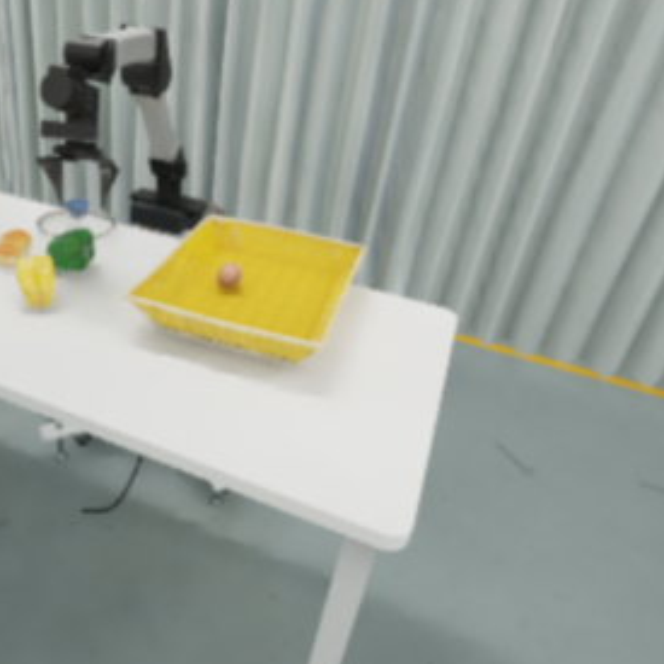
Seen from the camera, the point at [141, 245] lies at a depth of 1.261 meters.
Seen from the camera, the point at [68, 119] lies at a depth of 0.975 meters.
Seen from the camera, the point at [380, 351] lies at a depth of 1.070 meters.
